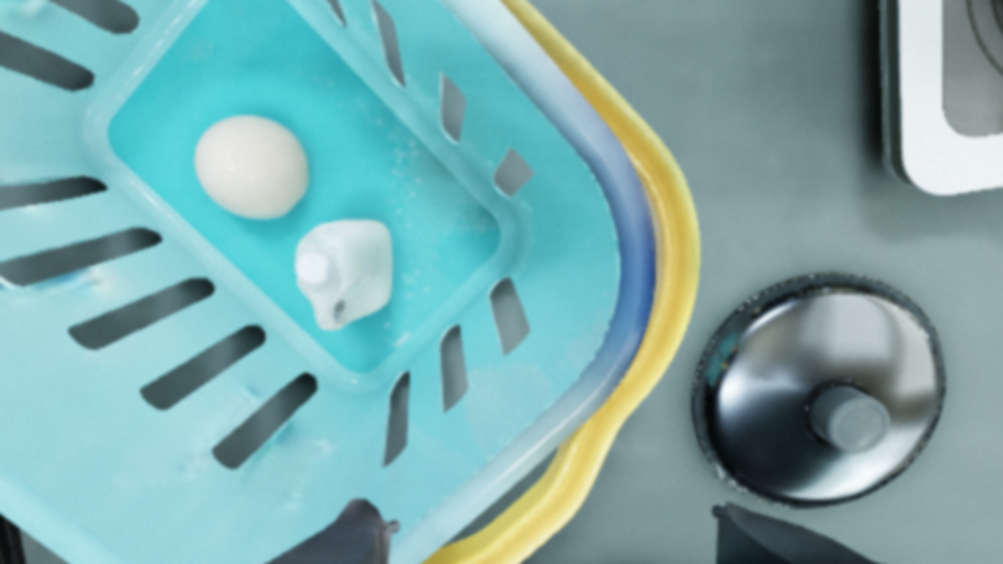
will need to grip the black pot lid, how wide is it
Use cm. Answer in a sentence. In reality, the black pot lid is 11 centimeters wide.
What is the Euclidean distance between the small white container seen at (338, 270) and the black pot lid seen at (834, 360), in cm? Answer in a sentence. The straight-line distance between the small white container seen at (338, 270) and the black pot lid seen at (834, 360) is 22 centimeters.
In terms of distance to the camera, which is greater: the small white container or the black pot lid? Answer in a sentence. Measured from the camera, the farther of the small white container and the black pot lid is the black pot lid.
